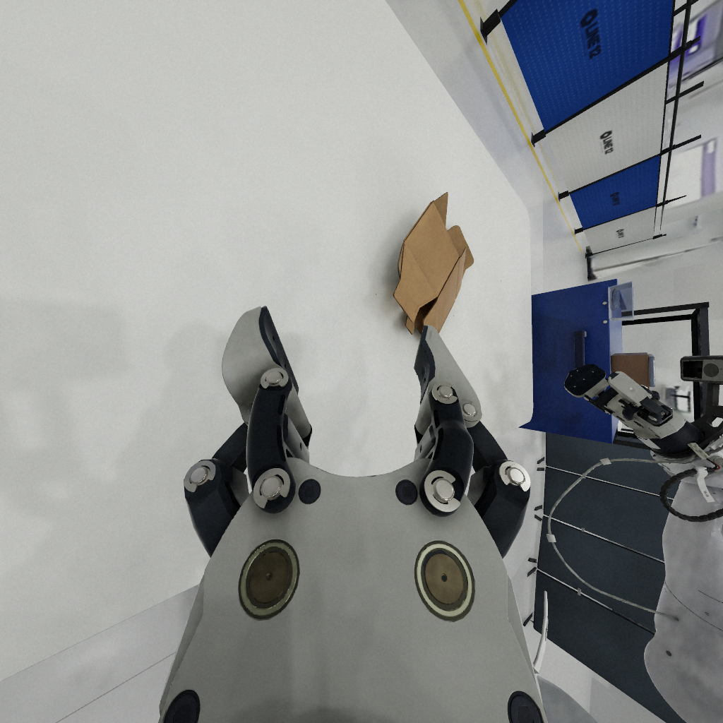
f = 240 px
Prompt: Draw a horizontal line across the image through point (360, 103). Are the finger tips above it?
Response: No.

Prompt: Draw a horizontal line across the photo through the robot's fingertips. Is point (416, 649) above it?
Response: No.

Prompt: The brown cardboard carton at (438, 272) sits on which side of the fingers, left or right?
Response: The answer is right.

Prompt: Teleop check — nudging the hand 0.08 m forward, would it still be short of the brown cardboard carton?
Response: Yes.

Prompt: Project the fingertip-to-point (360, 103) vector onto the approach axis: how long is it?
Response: Looks like 0.289 m.

